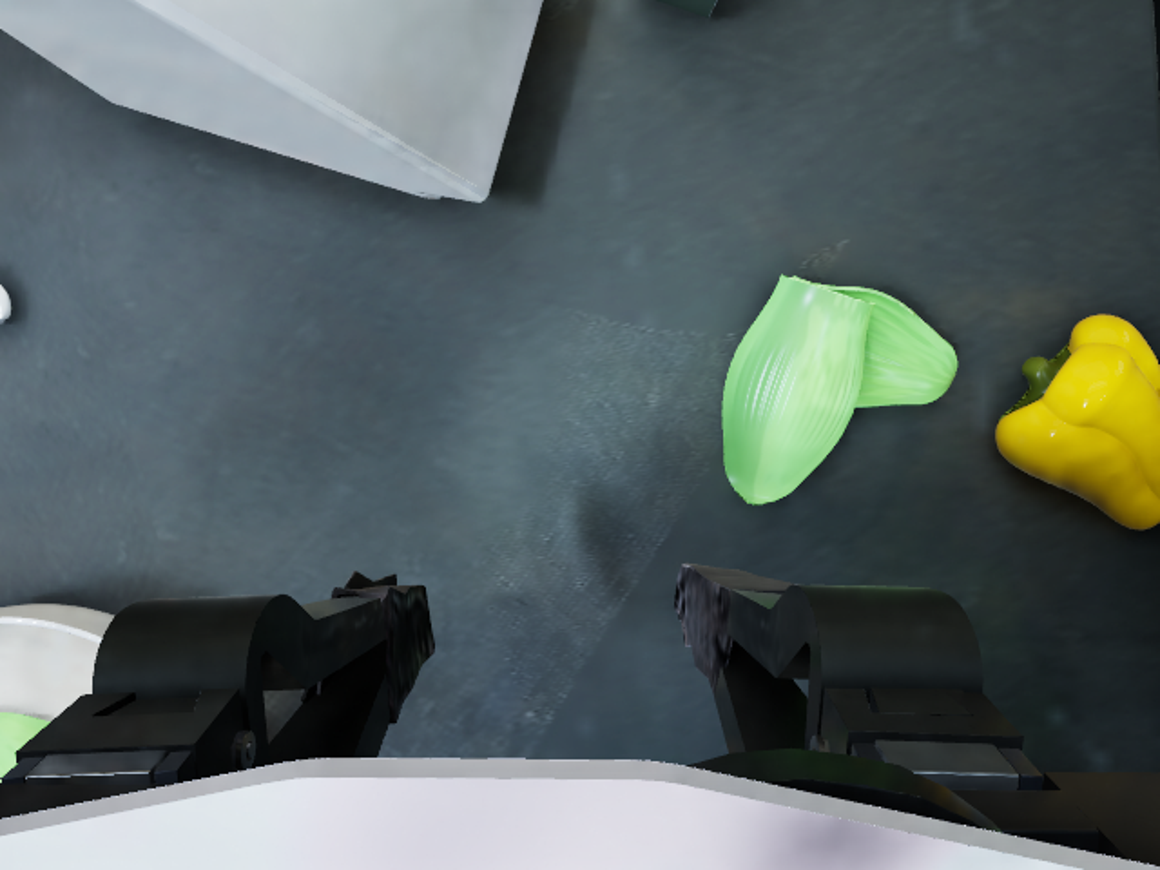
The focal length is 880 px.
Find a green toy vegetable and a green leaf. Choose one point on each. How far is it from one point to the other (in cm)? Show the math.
Green toy vegetable: pixel (800, 405), depth ≈ 24.3 cm
Green leaf: pixel (898, 374), depth ≈ 25.3 cm
Difference across the image ≈ 3.2 cm
Depth difference = 25.3 − 24.3 = 1.0 cm
Distance = √(difference across the image² + depth difference²) = √(3.2² + 1.0²) = 3.4 cm
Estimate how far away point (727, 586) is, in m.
0.160
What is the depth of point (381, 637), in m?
0.163
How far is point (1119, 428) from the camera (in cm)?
23.6
